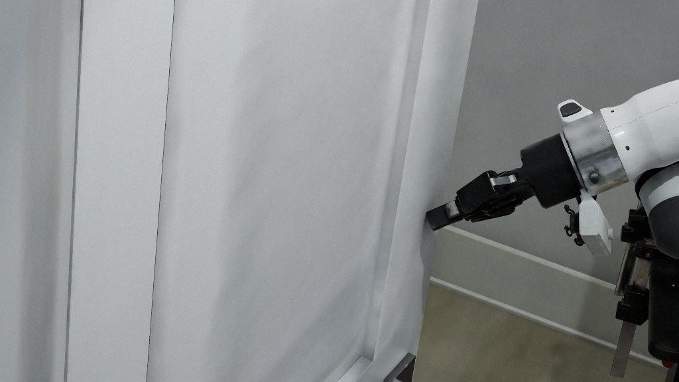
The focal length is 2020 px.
How much distance separates the camera from the point at (630, 290) (m)? Answer: 3.07 m from the camera.
Is the point at (345, 253) nearer than 3 m to the camera or not? Reply YES or NO. Answer: YES.
Is it the case that the point at (330, 290) is closer to the camera than the point at (283, 103)? Reply YES or NO. Answer: NO.
Which is nearer to the camera, would you say: the point at (307, 3) or the point at (542, 235)? Answer: It looks like the point at (307, 3) is nearer.
Camera distance of the point at (252, 108) (m)? Answer: The depth is 1.80 m.
